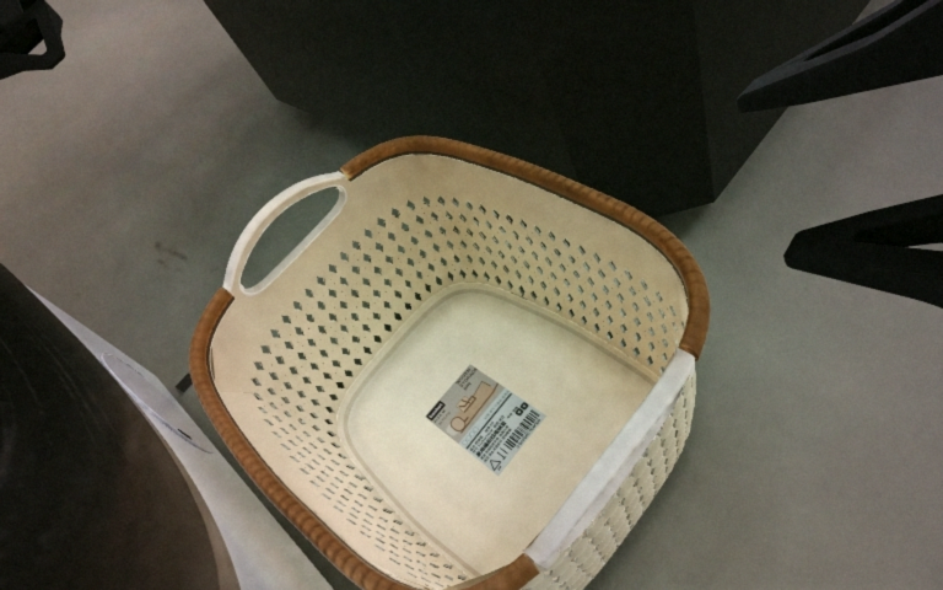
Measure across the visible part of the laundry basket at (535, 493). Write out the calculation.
Physical size ≈ 30.7 cm
Edge pixels: (225, 268), (666, 478)
Size in pixels = sqrt((666 - 225)^2 + (478 - 268)^2) = 488 px
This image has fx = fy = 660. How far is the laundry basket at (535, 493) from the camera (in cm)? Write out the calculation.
Depth = focal length * physical size / size in pixels = 660 * 30.7 / 488 = 41.5 cm
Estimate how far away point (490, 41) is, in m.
0.399
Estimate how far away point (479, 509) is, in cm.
44.4
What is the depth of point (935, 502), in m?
0.362
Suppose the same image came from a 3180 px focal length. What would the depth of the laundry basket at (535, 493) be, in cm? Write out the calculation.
Depth = focal length * physical size / size in pixels = 3180 * 30.7 / 488 = 200.1 cm
